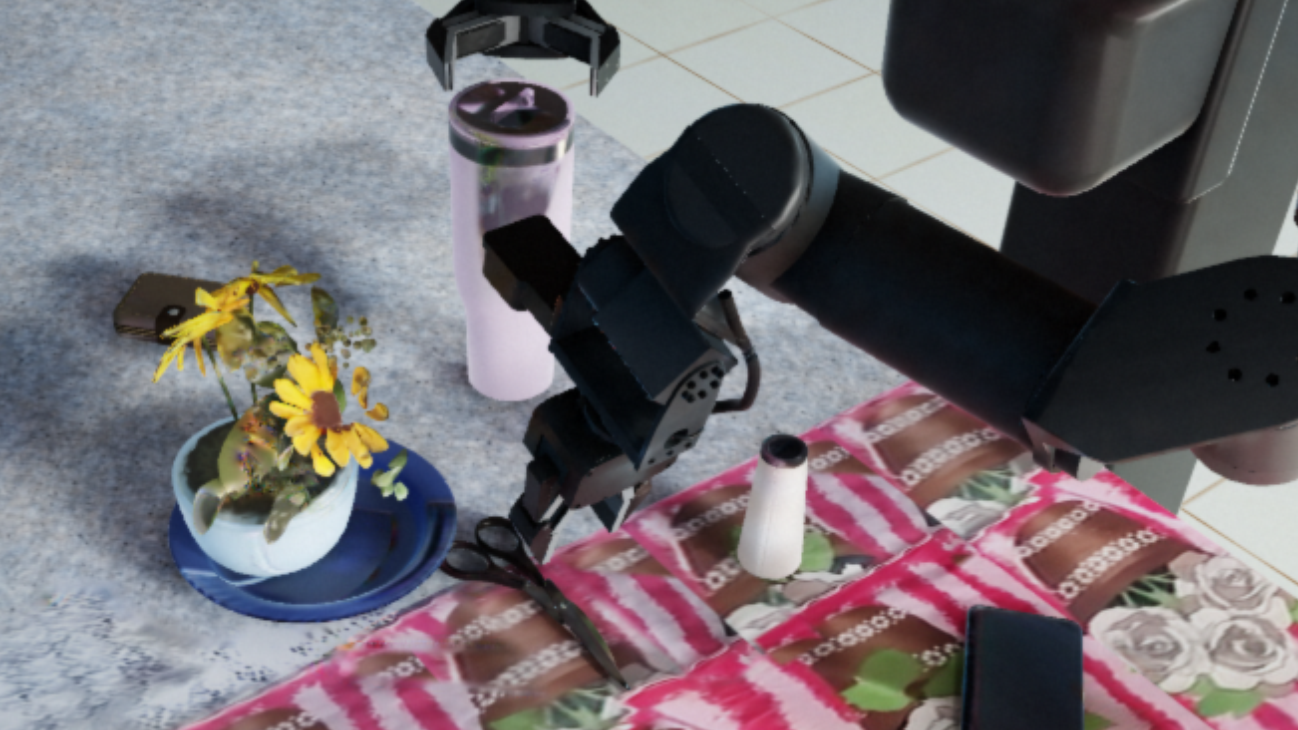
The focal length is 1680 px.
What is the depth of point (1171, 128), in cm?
107.8
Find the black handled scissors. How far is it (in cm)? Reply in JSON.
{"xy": [563, 613], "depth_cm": 114.3}
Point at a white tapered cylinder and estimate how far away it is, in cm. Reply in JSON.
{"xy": [780, 553], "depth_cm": 116.1}
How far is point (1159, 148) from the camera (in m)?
1.127
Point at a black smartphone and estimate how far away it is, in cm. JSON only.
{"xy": [1003, 695], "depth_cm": 109.2}
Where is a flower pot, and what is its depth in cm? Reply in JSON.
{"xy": [280, 475], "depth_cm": 111.5}
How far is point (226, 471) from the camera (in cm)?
109.4
